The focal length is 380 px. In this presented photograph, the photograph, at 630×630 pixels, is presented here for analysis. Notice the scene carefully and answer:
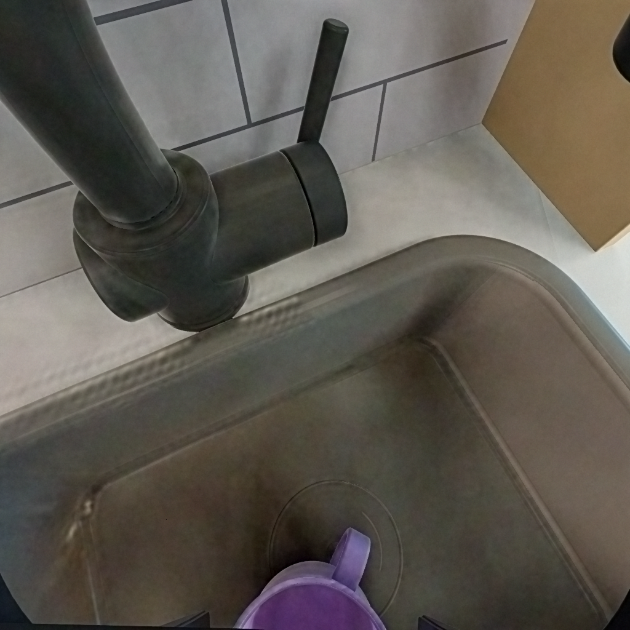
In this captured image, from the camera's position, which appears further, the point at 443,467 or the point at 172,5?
the point at 443,467

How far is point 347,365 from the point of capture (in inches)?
7.38

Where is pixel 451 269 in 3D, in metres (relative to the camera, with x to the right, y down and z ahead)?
(0.051, -0.017, 0.139)

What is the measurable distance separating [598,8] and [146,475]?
23.6 centimetres

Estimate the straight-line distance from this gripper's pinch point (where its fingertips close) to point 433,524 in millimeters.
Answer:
63

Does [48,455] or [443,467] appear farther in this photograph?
[443,467]

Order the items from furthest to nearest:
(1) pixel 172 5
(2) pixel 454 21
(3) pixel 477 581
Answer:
(3) pixel 477 581, (2) pixel 454 21, (1) pixel 172 5

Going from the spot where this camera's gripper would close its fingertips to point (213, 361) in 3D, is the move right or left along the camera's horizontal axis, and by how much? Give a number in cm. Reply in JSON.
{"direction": "left", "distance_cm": 3.3}

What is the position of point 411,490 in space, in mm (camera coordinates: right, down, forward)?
(43, 78, 167)

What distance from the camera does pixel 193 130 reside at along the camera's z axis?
0.114 m

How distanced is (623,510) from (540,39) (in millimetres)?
164

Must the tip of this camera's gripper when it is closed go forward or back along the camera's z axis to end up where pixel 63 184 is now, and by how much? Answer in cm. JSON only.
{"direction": "back", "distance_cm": 1.8}

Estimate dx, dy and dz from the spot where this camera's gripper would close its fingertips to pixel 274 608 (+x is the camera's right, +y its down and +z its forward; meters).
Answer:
(-0.015, 0.010, 0.020)

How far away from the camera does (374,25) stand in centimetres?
11.0

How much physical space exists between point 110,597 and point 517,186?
237 millimetres

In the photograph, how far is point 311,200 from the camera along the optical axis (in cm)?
10.5

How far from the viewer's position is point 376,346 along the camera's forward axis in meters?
0.185

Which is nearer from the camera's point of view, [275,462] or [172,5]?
[172,5]

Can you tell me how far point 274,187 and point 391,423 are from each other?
0.124 m

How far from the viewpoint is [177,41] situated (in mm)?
92

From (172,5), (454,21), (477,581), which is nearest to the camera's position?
(172,5)

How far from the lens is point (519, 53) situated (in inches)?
5.44

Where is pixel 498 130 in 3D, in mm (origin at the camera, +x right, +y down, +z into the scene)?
(78, -79, 161)

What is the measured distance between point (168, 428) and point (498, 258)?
145mm

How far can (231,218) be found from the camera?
10.1 centimetres

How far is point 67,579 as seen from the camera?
14.7cm

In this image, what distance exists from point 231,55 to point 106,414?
0.371 ft
